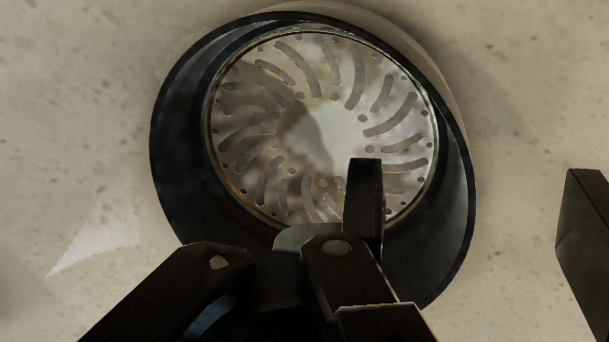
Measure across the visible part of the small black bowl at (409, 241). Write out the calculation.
Real size ≈ 8.6 cm
Edge pixels: (156, 96), (474, 181)
Size in pixels = √((474 − 156)² + (181 − 96)²) = 329 px
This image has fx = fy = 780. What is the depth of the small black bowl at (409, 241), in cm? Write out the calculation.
Depth = focal length × real size ÷ size in pixels = 780 × 8.6 ÷ 329 = 20.4 cm
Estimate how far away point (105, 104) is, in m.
0.236
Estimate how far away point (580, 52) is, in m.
0.206
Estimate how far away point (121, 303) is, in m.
0.109
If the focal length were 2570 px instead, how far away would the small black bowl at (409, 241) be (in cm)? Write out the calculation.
Depth = focal length × real size ÷ size in pixels = 2570 × 8.6 ÷ 329 = 67.2 cm
